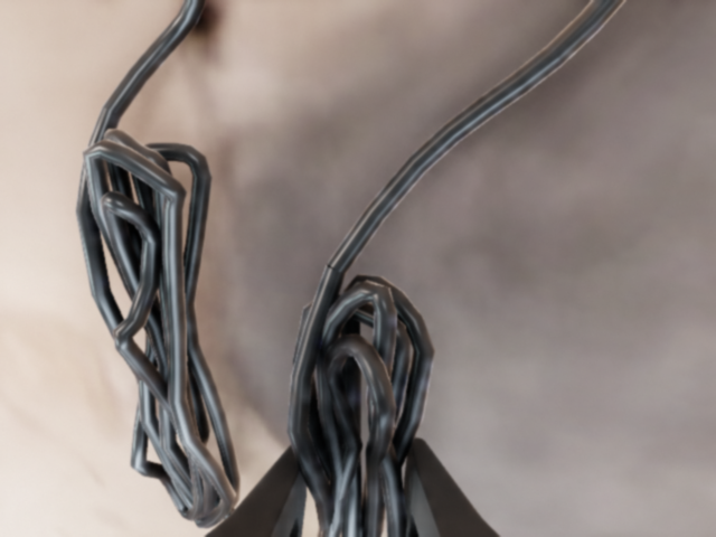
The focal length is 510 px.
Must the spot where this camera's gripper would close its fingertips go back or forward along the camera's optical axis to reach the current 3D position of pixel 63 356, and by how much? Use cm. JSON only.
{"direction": "forward", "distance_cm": 5.5}

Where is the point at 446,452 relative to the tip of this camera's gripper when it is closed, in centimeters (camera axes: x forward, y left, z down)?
(2.6, -2.4, 0.7)

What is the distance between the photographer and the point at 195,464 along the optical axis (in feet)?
0.434

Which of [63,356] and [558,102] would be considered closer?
[558,102]

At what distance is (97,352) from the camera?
0.161 m

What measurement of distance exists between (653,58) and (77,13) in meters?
0.120

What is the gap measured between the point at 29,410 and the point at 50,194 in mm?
90

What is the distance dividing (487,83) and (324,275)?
48 millimetres

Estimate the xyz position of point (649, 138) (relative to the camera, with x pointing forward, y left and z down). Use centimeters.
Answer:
(9.5, -5.4, -2.4)

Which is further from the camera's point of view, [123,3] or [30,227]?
[30,227]

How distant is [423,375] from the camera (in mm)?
94

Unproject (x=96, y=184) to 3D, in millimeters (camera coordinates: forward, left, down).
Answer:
(103, 52, -17)

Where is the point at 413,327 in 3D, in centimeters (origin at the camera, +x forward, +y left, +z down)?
(9.4, -1.0, 1.1)

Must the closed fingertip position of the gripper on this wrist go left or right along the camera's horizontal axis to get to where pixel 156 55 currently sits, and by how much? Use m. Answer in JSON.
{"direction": "left", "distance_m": 0.042}

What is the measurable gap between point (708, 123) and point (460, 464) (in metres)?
0.098

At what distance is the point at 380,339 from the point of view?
0.291ft

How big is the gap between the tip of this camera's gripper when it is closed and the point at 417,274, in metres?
0.044

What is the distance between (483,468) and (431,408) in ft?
0.072

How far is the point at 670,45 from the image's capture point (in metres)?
0.088

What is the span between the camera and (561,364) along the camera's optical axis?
4.64 inches

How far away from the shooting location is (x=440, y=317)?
0.122 m

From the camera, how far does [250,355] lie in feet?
0.471

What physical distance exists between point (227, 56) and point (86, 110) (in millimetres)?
42

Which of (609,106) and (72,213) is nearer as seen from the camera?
(609,106)

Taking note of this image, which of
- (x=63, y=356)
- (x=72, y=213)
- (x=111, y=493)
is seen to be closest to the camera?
(x=72, y=213)

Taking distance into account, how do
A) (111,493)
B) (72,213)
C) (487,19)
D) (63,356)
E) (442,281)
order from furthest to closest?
(111,493) → (63,356) → (72,213) → (442,281) → (487,19)

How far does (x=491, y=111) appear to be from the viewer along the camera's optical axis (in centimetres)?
8.7
